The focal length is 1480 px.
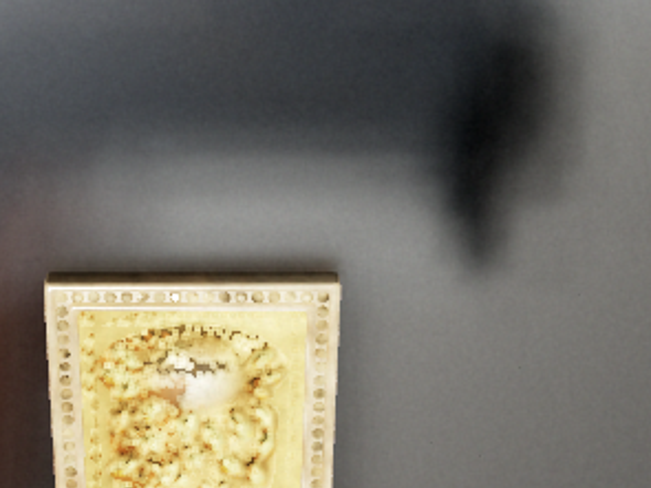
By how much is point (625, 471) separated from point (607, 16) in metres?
0.066

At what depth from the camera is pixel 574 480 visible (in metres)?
0.211

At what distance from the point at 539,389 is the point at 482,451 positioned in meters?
0.012

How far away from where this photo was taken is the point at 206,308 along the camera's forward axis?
0.190 m

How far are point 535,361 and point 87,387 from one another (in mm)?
60

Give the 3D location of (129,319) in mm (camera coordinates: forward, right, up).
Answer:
(192, -25, -10)

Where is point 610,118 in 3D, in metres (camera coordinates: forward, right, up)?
(0.188, 0.035, 0.015)

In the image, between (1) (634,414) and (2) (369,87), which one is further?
(1) (634,414)

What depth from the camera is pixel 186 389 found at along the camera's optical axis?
0.636 ft

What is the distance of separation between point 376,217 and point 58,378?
47 mm

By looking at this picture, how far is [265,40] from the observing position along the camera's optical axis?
0.180 m

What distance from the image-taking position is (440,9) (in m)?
0.180

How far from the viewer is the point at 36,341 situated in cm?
19.6

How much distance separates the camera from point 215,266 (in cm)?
19.3

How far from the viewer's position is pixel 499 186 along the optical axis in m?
0.191

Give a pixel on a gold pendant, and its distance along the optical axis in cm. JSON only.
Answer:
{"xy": [157, 484], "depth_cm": 20.1}
